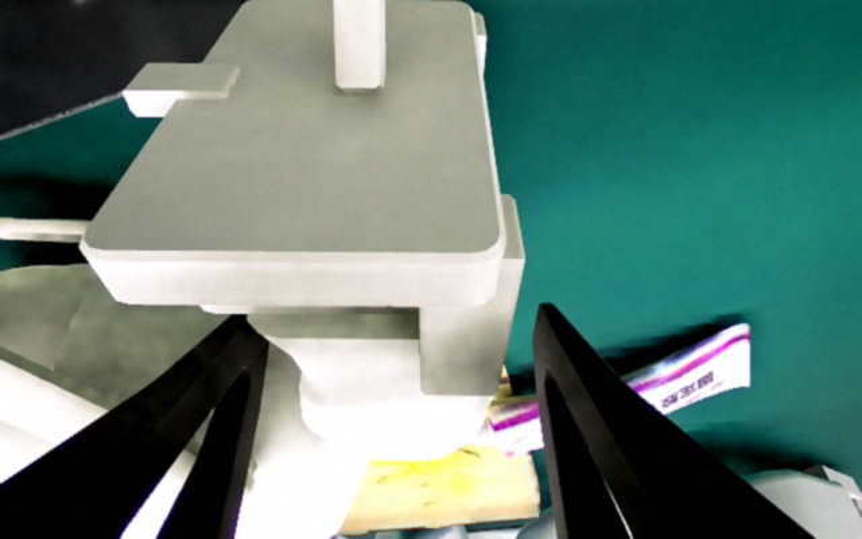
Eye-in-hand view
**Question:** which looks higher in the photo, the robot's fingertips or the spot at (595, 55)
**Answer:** The spot at (595, 55)

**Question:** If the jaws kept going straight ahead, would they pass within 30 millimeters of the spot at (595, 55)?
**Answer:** No

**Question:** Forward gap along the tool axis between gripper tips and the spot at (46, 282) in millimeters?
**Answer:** 30 millimeters

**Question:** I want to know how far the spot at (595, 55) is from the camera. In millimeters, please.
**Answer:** 145 millimeters

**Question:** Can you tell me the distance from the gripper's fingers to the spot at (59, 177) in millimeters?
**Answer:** 139 millimeters

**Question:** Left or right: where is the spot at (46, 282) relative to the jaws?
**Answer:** Left

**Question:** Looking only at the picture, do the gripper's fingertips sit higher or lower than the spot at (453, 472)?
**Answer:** Higher

